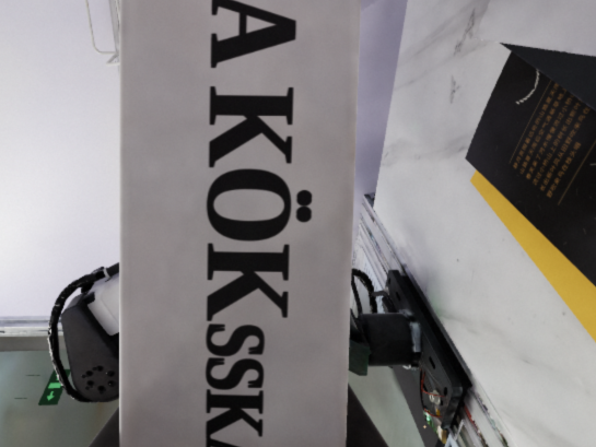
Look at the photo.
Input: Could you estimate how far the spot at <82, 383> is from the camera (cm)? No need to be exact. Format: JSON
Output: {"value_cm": 45}
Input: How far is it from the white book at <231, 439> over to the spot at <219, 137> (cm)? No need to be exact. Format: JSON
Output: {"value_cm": 5}
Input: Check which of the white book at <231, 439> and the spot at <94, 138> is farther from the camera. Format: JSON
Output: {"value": "spot at <94, 138>"}
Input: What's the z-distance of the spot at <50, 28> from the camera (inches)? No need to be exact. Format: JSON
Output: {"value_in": 22}
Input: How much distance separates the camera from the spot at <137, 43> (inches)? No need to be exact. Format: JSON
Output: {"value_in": 2}
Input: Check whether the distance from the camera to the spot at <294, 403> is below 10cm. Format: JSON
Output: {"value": true}
